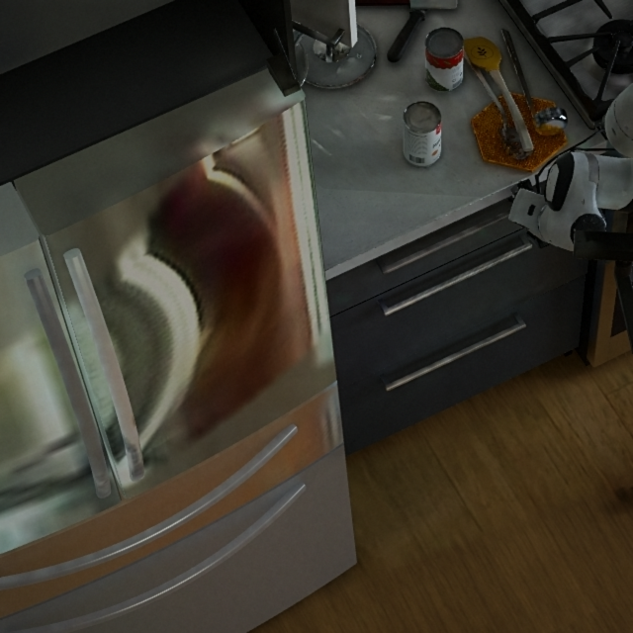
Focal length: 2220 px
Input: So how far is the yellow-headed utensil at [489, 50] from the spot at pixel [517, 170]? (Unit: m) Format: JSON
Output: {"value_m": 0.28}
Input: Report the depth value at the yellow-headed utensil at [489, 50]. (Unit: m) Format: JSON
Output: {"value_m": 4.43}
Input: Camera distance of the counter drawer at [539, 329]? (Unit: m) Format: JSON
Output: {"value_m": 4.89}
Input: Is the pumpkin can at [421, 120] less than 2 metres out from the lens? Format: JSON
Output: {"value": false}
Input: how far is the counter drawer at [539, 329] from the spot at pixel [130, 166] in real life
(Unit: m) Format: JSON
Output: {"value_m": 1.75}
